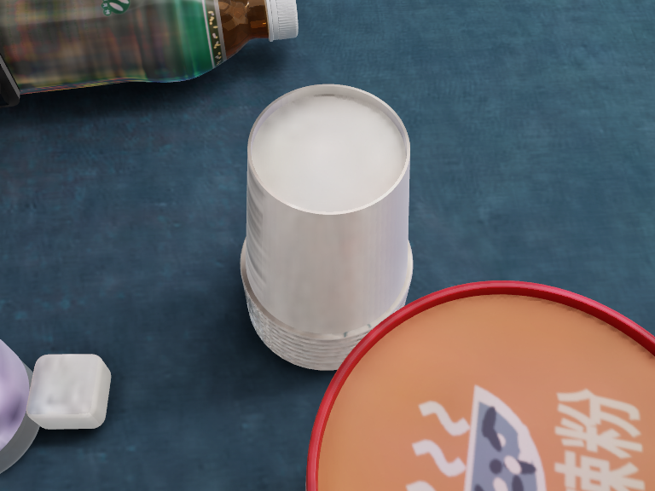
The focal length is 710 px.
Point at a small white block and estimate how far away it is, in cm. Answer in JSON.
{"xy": [62, 377], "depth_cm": 29.1}
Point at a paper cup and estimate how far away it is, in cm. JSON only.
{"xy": [332, 226], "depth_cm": 22.7}
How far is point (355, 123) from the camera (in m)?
0.246
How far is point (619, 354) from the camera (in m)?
0.203
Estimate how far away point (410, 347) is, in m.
0.204
